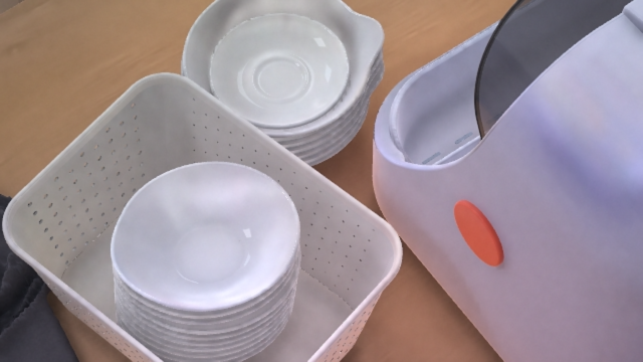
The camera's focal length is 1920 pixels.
How far away from the viewer does the white bowl at pixel (x=198, y=46) sit in centimetres? Reply in plain English. It's about 117.8 centimeters away.
How far away from the viewer does the white saucer at pixel (x=287, y=78) sit in centimetres? Reply in plain English. It's about 118.6 centimeters away.
How far away from the viewer does the point at (x=199, y=316) sit in centimetres? Reply in plain English. It's about 105.5 centimeters away.
How far away from the viewer does the point at (x=379, y=129) sit in centimetres? Reply in plain English. It's about 114.6 centimeters away.
How far away from the viewer does the point at (x=180, y=26) sit in centimetres? Reply in plain English. It's about 127.6 centimeters away.
How far away from the viewer does the point at (x=15, y=232) sit in centimetres? Reply in plain English. It's about 110.0 centimeters away.
